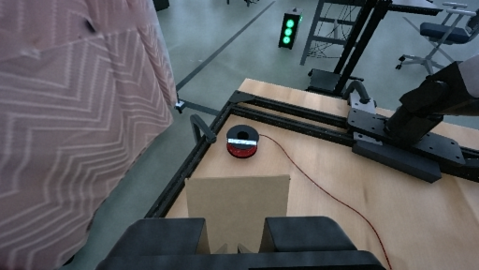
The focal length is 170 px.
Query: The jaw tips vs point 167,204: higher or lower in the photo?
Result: Lower.
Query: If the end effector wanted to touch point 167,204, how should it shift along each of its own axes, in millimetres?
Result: 99 millimetres to the left, then 49 millimetres down, then 116 millimetres forward.
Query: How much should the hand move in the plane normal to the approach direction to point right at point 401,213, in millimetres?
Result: 279 millimetres to the right, then 77 millimetres down.
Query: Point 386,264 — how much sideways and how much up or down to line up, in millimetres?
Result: 210 millimetres to the right, then 110 millimetres down.
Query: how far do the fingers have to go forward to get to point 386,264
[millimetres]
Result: About 57 millimetres.
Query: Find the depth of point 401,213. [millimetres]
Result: About 282 millimetres.
